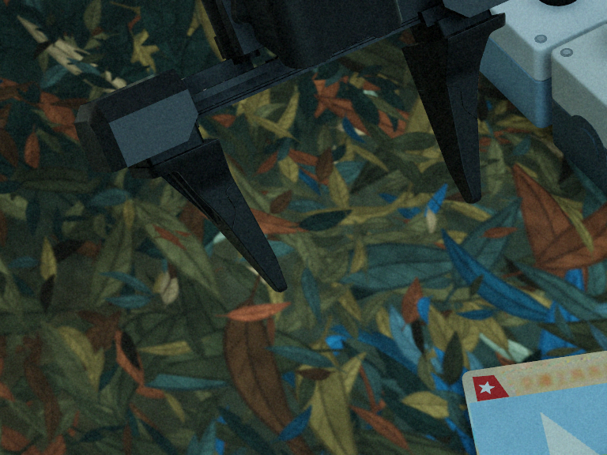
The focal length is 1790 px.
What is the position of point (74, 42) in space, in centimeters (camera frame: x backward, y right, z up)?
(-113.7, -14.5, 11.8)

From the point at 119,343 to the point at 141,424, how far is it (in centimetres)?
5.8

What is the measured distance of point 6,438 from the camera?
36.42 inches

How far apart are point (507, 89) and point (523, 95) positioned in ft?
0.064

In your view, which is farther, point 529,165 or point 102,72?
point 102,72

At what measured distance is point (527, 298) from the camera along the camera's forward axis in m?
0.947

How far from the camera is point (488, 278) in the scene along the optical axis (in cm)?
96.1

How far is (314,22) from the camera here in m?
0.647

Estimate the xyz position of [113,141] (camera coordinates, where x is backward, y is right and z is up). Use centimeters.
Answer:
(-68.1, -7.2, 3.3)

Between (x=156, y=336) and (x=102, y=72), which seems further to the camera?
(x=102, y=72)

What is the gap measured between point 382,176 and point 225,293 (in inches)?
4.66

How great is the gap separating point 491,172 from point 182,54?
223mm

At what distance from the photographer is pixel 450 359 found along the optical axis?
3.040 ft

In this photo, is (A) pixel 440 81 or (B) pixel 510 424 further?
(B) pixel 510 424

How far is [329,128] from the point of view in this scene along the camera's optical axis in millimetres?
1054

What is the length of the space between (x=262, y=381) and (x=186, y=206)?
139mm

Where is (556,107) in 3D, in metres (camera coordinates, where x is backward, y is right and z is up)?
(-0.998, 0.141, 0.067)

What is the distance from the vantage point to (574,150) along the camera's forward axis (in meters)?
1.002

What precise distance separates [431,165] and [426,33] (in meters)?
0.284

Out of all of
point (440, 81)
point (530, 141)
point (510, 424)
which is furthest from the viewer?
point (530, 141)

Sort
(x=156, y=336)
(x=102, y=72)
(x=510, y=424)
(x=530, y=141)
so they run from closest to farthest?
1. (x=510, y=424)
2. (x=156, y=336)
3. (x=530, y=141)
4. (x=102, y=72)

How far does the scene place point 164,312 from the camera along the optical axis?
0.970 m

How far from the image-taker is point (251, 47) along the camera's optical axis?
0.692 meters
